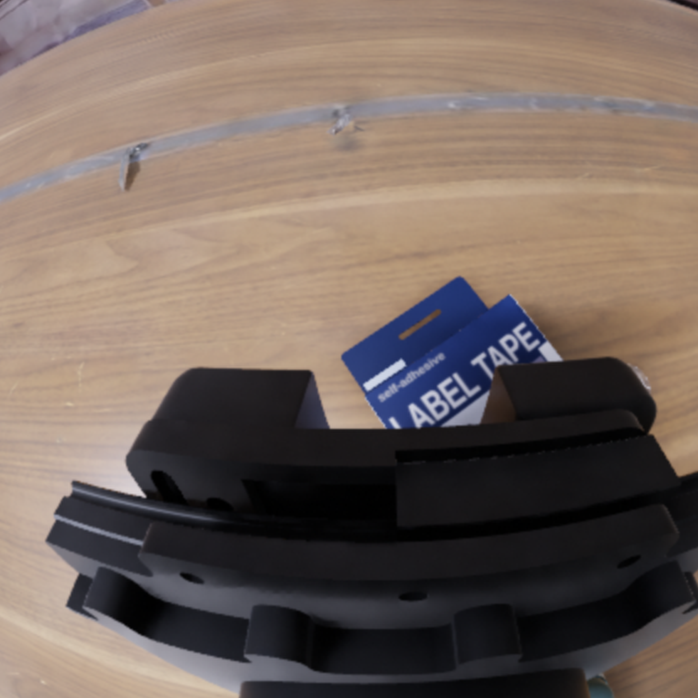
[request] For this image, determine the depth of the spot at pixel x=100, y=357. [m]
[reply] 0.227 m
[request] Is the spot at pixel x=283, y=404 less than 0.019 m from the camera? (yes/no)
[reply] no
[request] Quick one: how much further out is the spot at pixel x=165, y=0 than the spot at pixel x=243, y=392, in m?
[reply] 0.293 m
